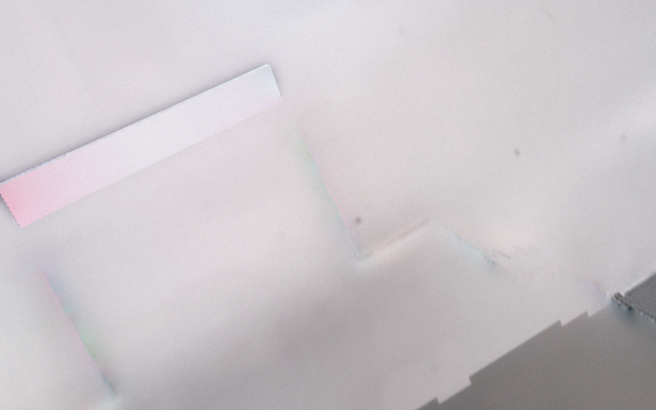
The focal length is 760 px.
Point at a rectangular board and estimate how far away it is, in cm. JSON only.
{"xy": [96, 167], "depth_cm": 63.8}
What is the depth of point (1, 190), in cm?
61.1
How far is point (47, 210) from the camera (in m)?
0.63
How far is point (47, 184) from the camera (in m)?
0.62
